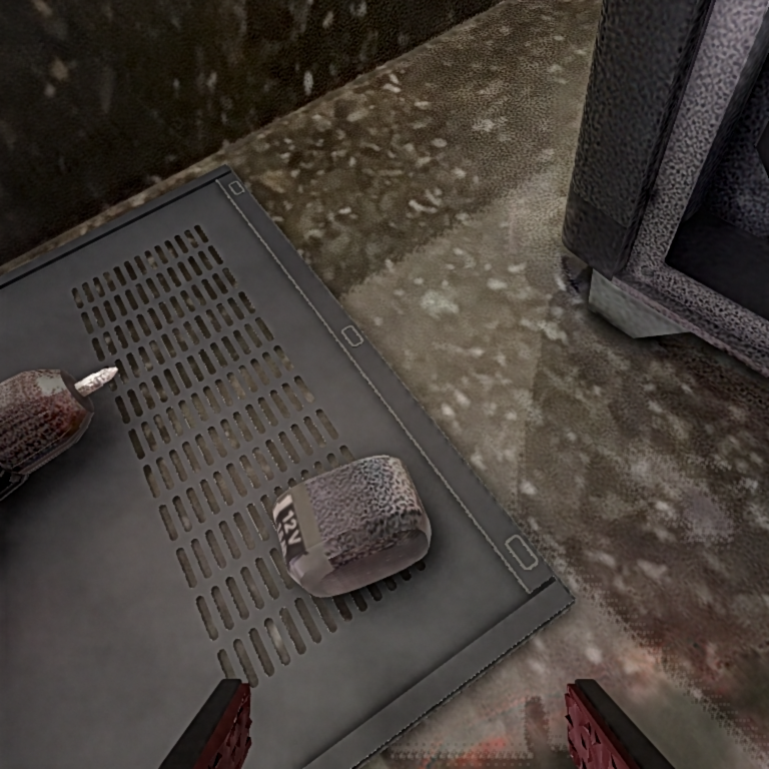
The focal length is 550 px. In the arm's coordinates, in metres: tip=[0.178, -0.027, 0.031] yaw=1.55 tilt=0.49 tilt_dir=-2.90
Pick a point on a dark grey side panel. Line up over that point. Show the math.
Dark grey side panel: at (105, 632)
Going straight down, the gripper lands at: (427, 717)
Gap right in the picture ≈ -0.132 m
Gap up in the picture ≈ 0.031 m
Picture right, in the arm's axes = (cos(yaw), sin(yaw)) = (cos(1.55), sin(1.55)) = (0.021, 1.000)
Picture up, in the arm's axes = (-sin(yaw), cos(yaw)) = (-1.000, 0.021)
Move = gap right * picture right + gap up * picture up = -0.132 * (0.021, 1.000) + 0.031 * (-1.000, 0.021) = (-0.034, -0.131) m
Goal = tip + move = (0.178, -0.027) + (-0.034, -0.131) = (0.144, -0.158) m
Distance to move = sqrt((-0.034)^2 + (-0.131)^2) = 0.135 m
Lined up before moving (within 0.02 m)? 0.135 >= 0.02, so no
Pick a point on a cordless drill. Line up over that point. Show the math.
Cordless drill: at (52, 402)
Going straight down, the gripper lands at: (427, 717)
Gap right in the picture ≈ -0.157 m
Gap up in the picture ≈ 0.119 m
Picture right, in the arm's axes = (cos(yaw), sin(yaw)) = (cos(1.55), sin(1.55)) = (0.021, 1.000)
Picture up, in the arm's axes = (-sin(yaw), cos(yaw)) = (-1.000, 0.021)
Move = gap right * picture right + gap up * picture up = -0.157 * (0.021, 1.000) + 0.119 * (-1.000, 0.021) = (-0.122, -0.155) m
Goal = tip + move = (0.178, -0.027) + (-0.122, -0.155) = (0.056, -0.182) m
Distance to move = sqrt((-0.122)^2 + (-0.155)^2) = 0.197 m
Lined up before moving (within 0.02 m)? 0.197 >= 0.02, so no
